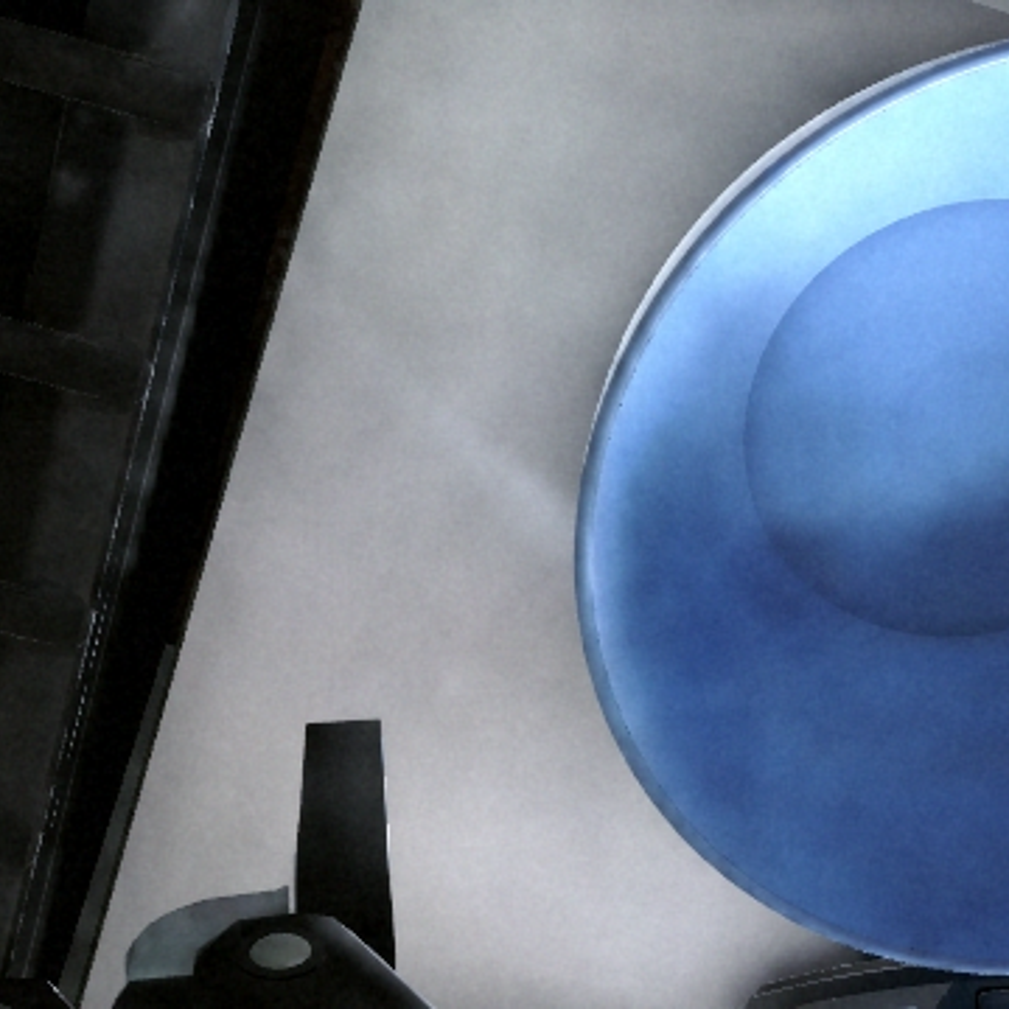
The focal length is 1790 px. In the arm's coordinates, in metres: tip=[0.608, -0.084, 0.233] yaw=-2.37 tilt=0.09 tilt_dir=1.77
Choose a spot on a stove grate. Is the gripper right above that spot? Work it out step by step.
Stove grate: pixel (127, 121)
Spot straight below the gripper: (557, 279)
Gap right in the picture ~ -0.076 m
Gap up in the picture ~ 0.038 m
Picture right, in the arm's axes = (cos(yaw), sin(yaw)) = (cos(-2.37), sin(-2.37)) = (-0.717, -0.697)
Picture up, in the arm's axes = (-sin(yaw), cos(yaw)) = (0.697, -0.717)
Move = gap right * picture right + gap up * picture up = -0.076 * (-0.717, -0.697) + 0.038 * (0.697, -0.717) = (0.081, 0.026) m
Target = tip + move = (0.608, -0.084) + (0.081, 0.026) = (0.689, -0.058) m
Length of the move = sqrt(0.081**2 + 0.026**2) = 0.085 m
Lined up (within 0.02 m)? 0.085 >= 0.02, so no
